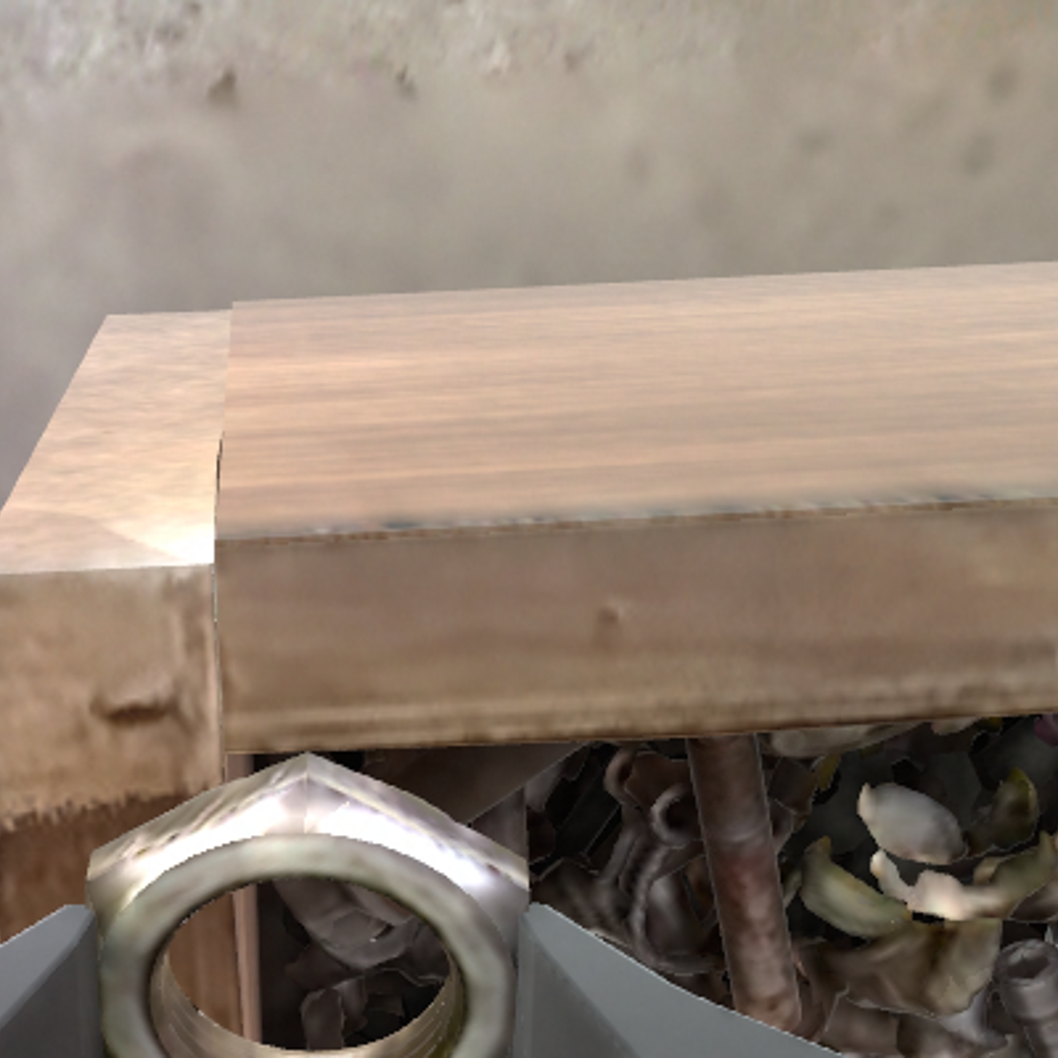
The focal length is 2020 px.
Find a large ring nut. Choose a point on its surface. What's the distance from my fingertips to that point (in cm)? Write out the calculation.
Where the fingertips would meet: at (306, 973), depth ~ 16.6 cm
Large ring nut: at (474, 1003), depth ~ 16.0 cm
Forward = object depth - fingertip depth = 16.0 - 16.6 = -0.6 cm
Right of the fingertips ~ 1.3 cm
Down from the fingertips ~ 0.1 cm
Distance = sqrt(forward**2 + right**2 + down**2) = sqrt((-0.6)**2 + 1.3**2 + 0.1**2) = 1.4 cm
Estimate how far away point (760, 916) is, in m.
0.305
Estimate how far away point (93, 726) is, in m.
0.203
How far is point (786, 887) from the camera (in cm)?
32.5
